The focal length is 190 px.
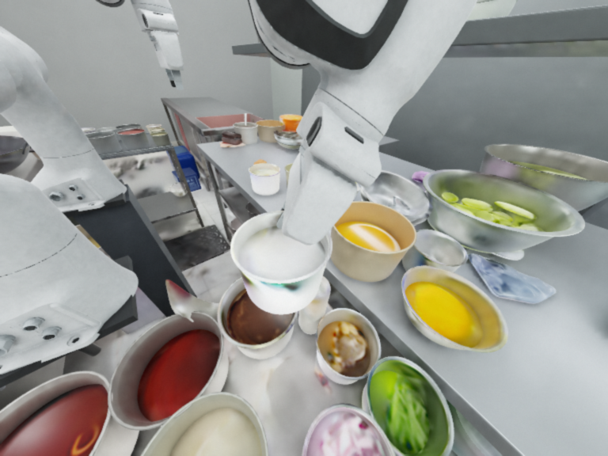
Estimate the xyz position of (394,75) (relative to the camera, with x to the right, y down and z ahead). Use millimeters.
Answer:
(75, -127, 156)

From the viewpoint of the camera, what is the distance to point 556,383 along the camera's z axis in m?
0.328

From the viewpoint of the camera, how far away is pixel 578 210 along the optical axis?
0.651 m

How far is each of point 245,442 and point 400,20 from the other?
0.524m

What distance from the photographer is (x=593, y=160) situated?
0.723 m

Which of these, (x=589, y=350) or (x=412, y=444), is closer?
(x=412, y=444)

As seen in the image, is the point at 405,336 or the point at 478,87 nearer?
the point at 405,336

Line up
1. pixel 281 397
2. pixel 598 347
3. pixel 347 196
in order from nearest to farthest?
pixel 347 196
pixel 281 397
pixel 598 347

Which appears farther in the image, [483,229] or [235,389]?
[483,229]

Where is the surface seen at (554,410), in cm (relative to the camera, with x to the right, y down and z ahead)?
(40.0, 29.2, 30.0)

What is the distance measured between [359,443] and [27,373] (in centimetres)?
48.8

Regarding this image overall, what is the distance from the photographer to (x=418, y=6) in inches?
5.27

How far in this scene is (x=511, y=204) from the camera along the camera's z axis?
657 mm

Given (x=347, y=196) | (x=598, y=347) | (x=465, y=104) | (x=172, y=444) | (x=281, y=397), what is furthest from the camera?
(x=465, y=104)

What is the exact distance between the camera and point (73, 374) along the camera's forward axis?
0.284m

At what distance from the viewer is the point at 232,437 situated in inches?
11.33

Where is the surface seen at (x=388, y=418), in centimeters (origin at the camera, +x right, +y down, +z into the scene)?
(14.0, 31.6, 31.1)

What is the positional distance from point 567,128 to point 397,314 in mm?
1774

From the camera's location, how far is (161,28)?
0.460 m

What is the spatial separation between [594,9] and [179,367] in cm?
88.6

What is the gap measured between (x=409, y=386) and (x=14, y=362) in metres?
0.617

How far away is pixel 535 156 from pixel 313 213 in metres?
1.267

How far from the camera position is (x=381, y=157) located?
1228mm
